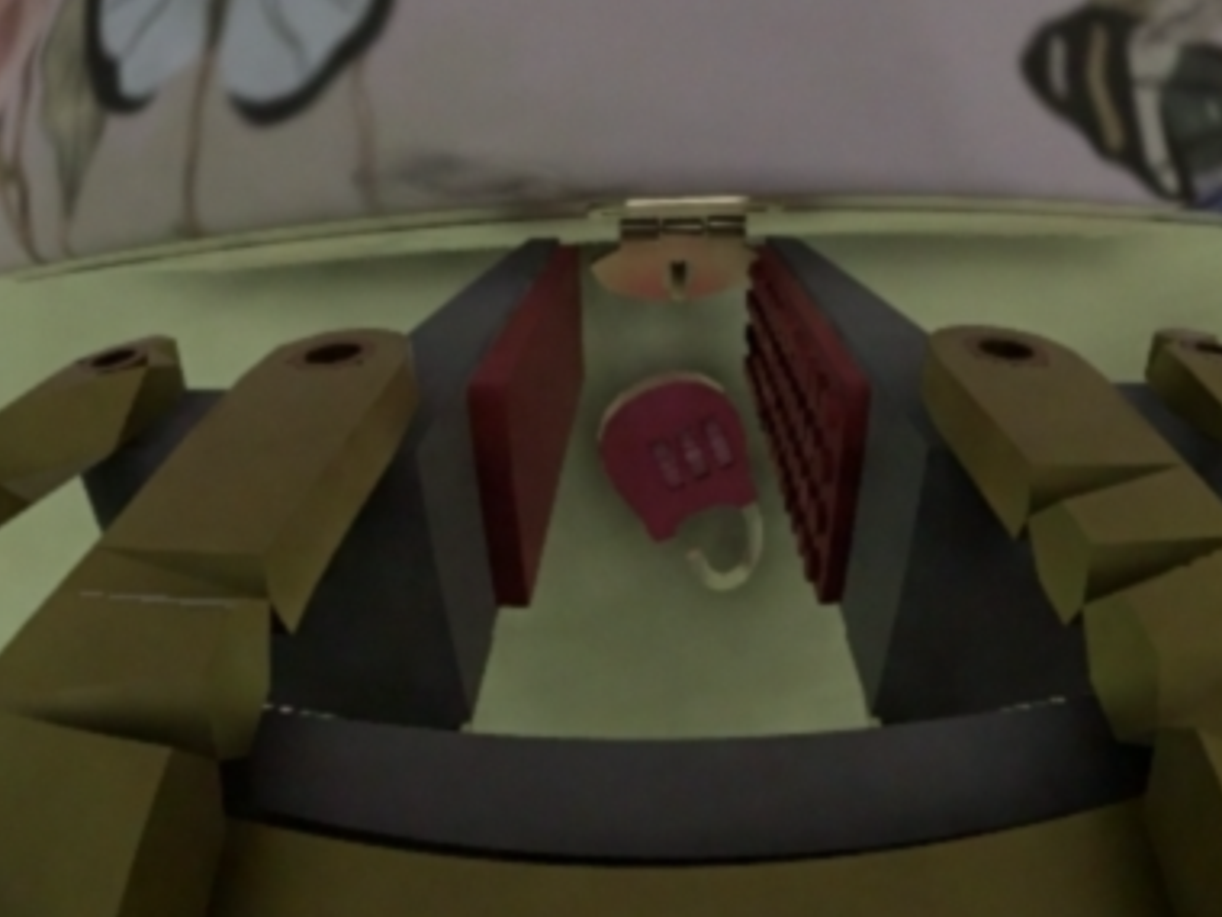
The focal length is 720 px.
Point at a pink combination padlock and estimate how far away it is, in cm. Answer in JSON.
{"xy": [647, 464], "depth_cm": 15.0}
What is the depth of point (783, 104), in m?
0.073
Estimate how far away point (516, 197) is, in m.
0.075
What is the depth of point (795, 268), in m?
0.085
